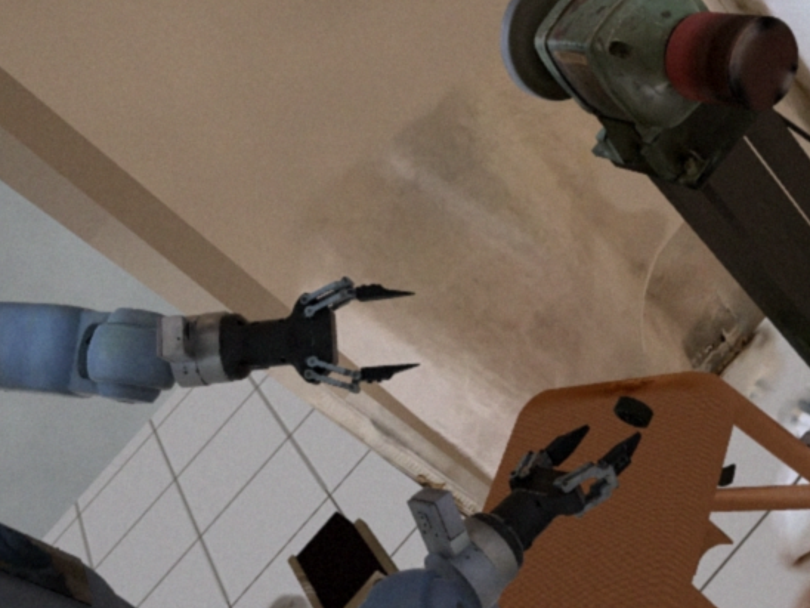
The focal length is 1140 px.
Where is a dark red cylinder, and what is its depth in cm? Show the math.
Pixel: (744, 67)
Edges: (665, 56), (797, 65)
Size in the image = √((797 − 665)² + (65 − 56)²) = 132 px
Physical size ≈ 11.6 cm
Distance = focal length × physical size ÷ size in the image = 1140 × 11.6 ÷ 132 = 100.2 cm
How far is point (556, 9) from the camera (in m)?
1.156
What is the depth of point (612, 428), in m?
1.257
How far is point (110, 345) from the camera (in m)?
1.157
